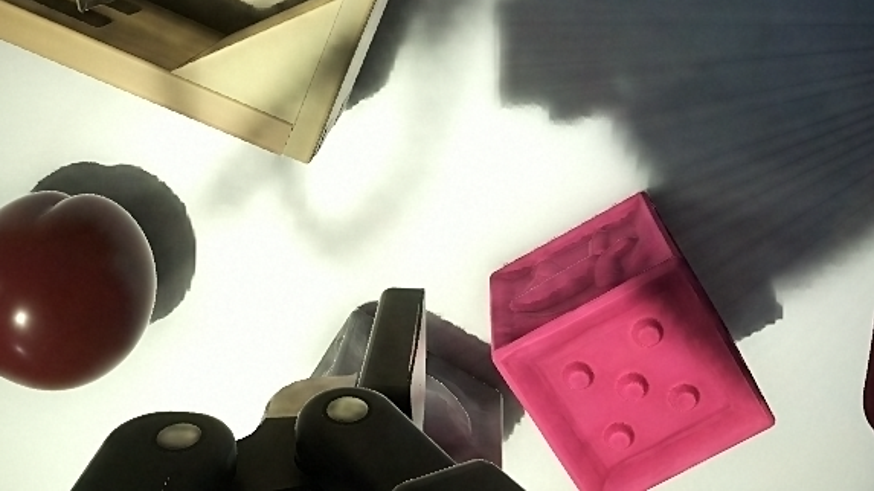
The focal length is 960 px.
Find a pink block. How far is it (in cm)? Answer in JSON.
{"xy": [612, 349], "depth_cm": 24.2}
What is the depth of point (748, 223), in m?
0.285
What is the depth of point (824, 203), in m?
0.283
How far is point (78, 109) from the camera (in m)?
0.275
